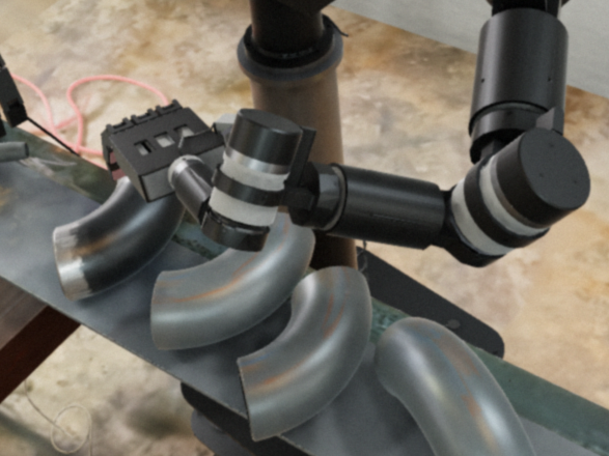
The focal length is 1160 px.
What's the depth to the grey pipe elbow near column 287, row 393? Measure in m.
around 1.47 m
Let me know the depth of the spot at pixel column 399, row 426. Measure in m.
around 1.53 m
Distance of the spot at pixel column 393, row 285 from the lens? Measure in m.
around 2.76 m
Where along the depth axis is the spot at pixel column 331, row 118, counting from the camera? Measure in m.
around 1.98 m
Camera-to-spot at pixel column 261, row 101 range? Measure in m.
around 1.94 m
